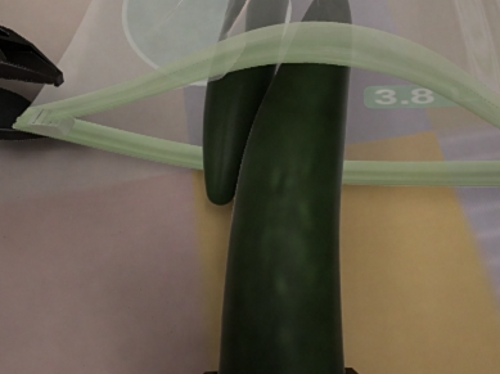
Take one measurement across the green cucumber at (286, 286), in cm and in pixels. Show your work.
Real span ≈ 3.8 cm
Endpoints: (223, 287), (340, 286)
Span in pixels = √((340 - 223)² + (287 - 286)²) = 117 px
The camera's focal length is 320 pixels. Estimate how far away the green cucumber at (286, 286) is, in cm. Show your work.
Distance from the camera = focal length × real span / span in pixels = 320 × 3.8 / 117 = 10.4 cm
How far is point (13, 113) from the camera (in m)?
0.156
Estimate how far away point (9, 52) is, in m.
0.139
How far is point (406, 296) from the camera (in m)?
0.156
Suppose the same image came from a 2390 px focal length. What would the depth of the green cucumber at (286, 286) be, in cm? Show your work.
Distance from the camera = focal length × real span / span in pixels = 2390 × 3.8 / 117 = 77.6 cm
